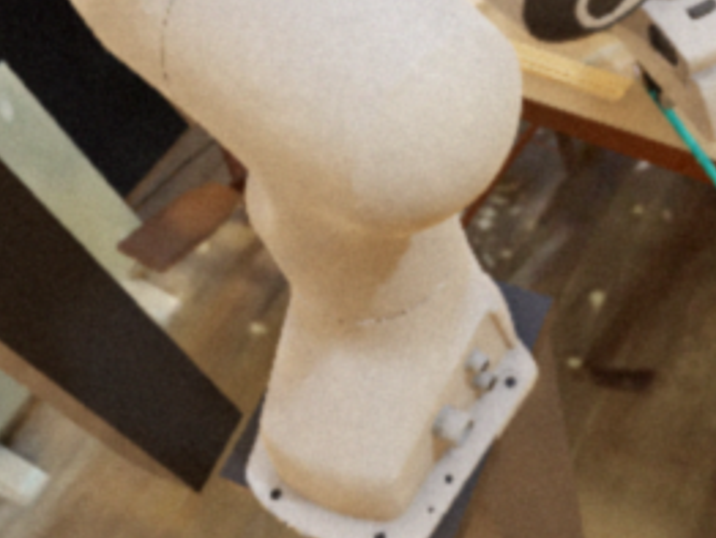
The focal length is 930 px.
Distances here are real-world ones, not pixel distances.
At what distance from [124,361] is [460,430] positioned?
2.668 ft

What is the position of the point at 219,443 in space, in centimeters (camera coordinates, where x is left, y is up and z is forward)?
(21.7, -28.0, 160.7)

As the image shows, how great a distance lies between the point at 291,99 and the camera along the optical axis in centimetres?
34.2

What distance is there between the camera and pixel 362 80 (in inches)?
12.92

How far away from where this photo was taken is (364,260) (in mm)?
490

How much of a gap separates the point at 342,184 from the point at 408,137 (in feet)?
0.103

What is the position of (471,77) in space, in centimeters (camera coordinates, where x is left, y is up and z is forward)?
(-4.1, 7.0, 33.4)

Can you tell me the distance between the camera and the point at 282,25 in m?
0.343

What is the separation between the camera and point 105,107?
1.847 meters

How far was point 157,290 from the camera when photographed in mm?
1787

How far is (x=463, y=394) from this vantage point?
0.626 meters

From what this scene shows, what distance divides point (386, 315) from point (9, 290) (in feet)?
2.226

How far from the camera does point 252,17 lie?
351 millimetres

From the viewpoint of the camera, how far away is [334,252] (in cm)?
47.5

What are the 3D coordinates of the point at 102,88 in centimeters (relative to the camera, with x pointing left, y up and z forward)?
(47.7, 34.5, 183.0)

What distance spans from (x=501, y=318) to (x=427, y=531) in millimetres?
144
